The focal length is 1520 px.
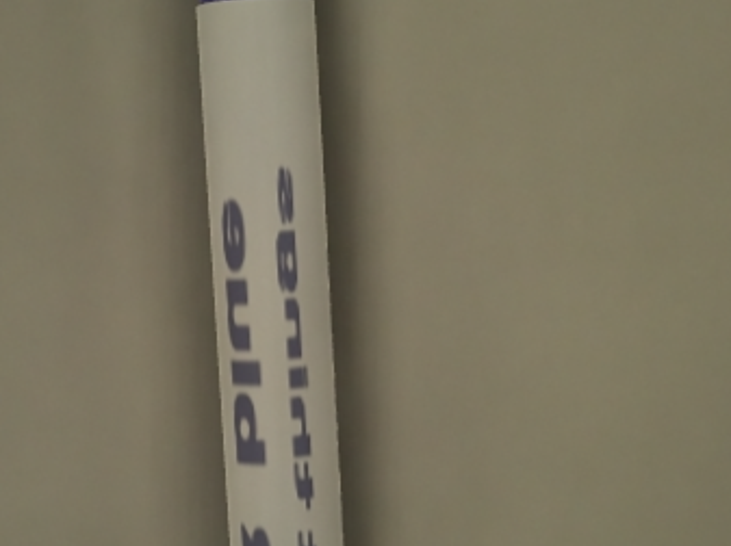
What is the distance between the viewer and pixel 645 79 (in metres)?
0.113

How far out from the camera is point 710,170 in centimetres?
11.4

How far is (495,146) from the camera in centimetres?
11.3

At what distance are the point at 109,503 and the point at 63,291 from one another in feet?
0.054

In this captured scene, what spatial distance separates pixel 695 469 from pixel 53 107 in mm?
55

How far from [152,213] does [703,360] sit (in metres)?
0.042

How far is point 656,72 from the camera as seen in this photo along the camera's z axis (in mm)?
113

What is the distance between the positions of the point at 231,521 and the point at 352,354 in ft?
0.051

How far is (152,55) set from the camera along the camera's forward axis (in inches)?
4.36

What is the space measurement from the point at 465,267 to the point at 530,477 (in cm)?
1.7

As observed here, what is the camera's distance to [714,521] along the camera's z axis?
116 mm

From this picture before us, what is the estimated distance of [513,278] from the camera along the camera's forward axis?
0.114 m

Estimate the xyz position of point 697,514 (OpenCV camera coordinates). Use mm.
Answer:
(25, 18, 116)

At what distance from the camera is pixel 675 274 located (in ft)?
0.376

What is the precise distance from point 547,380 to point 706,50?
2.7cm

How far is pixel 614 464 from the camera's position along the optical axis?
0.115 m

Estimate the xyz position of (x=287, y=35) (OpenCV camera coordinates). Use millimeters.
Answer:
(-5, -16, 103)

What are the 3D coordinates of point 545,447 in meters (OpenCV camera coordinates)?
(0.013, 0.013, 0.115)
